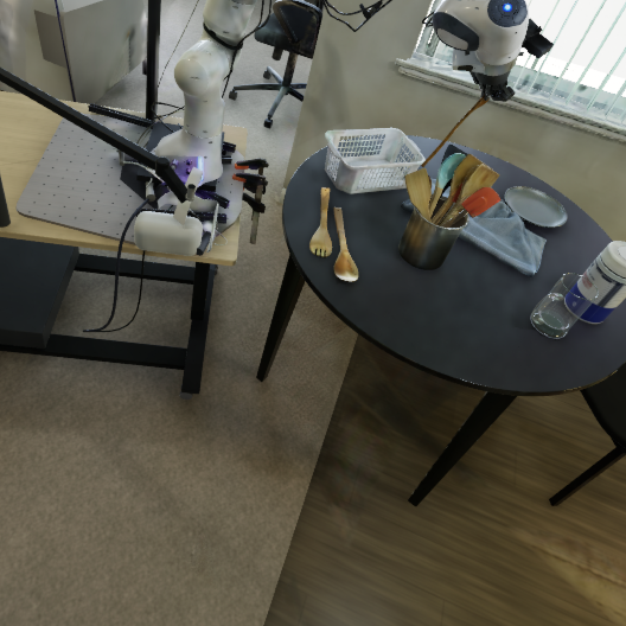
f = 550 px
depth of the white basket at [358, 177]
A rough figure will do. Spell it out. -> One hundred sixty-five centimetres
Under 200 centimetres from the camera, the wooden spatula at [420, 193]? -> Yes
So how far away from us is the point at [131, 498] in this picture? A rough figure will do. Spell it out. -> One hundred seventy-three centimetres
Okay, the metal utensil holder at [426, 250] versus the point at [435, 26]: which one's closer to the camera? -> The point at [435, 26]
